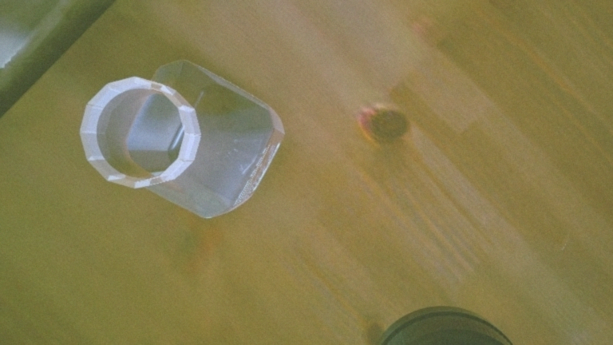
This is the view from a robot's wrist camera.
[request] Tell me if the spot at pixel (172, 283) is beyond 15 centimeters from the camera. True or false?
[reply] True.
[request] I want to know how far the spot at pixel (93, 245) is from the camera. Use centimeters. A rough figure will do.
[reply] 37
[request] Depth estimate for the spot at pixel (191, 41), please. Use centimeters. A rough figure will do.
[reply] 36
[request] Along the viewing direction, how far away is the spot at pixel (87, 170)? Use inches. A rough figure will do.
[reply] 14
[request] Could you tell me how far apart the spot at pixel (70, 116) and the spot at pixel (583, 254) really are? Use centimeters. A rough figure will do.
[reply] 36
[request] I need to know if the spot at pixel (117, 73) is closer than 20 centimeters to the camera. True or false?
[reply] False.
